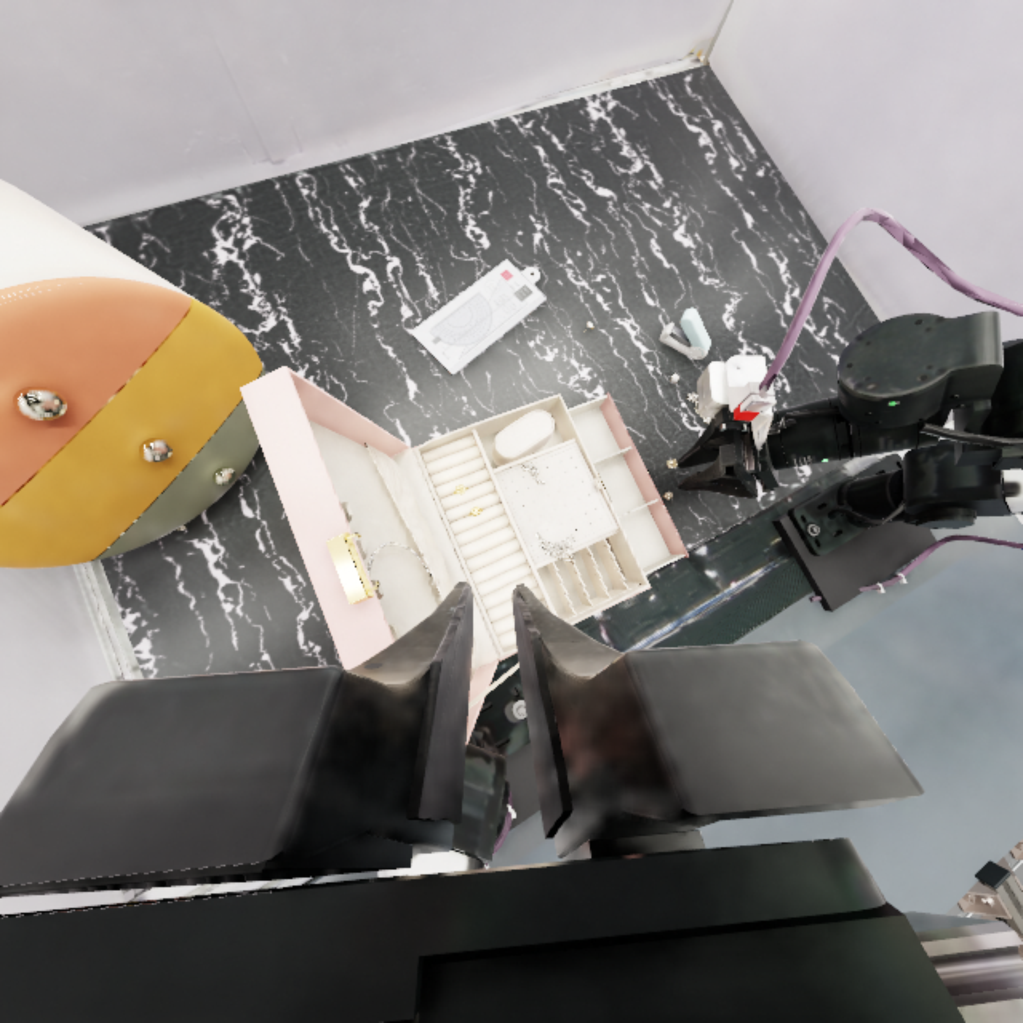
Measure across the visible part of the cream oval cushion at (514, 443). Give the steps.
True size ≈ 7.8 cm
Opposite edges: (492, 458), (552, 418)
Size in the image = √((552 − 492)² + (458 − 418)²) = 72 px
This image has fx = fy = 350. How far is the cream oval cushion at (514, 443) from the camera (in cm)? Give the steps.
Depth = focal length × true size / size in the image = 350 × 7.8 / 72 = 37.9 cm
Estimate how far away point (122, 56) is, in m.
0.354
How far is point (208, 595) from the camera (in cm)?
38.3
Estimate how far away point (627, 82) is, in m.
0.620
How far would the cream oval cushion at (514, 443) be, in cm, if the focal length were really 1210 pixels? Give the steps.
Depth = focal length × true size / size in the image = 1210 × 7.8 / 72 = 131.1 cm
